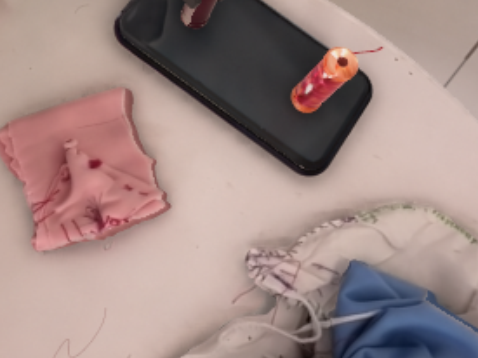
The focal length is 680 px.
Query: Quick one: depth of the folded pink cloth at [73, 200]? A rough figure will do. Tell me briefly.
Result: Close to 38 centimetres.
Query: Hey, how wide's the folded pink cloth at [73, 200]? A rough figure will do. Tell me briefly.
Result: Approximately 7 centimetres.
